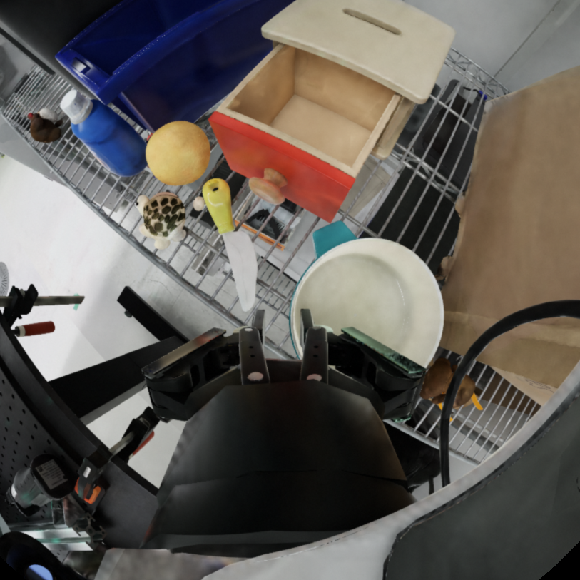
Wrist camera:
Work out how far the spotted toy seen at (156, 210) is from the camera's viewpoint. (in mm) It's 231 mm away.
Report the point-to-point distance between the blue detergent bottle seen at (118, 148) and the cylinder seen at (44, 471). (in mm) That's roughly 354 mm.
Need depth of the blue detergent bottle seen at (118, 148) from the camera. (in mm) The blue detergent bottle seen at (118, 148) sits about 201 mm away.
Find the distance between the knife seen at (236, 252) and the camera. (in mm) The camera is 256 mm from the knife seen at (236, 252).
Is the spot at pixel (209, 98) nearer to the point the photo was taken from than the spot at pixel (424, 0)? Yes
